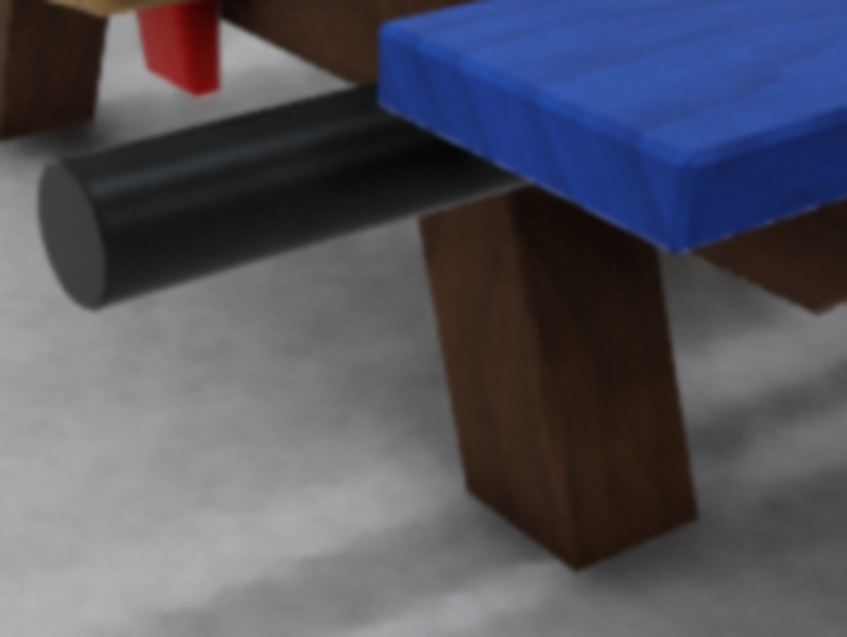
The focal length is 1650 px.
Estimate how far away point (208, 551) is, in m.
0.155
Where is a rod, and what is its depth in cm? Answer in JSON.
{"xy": [99, 211], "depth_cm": 11.1}
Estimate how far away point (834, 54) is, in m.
0.101
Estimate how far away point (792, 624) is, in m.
0.144
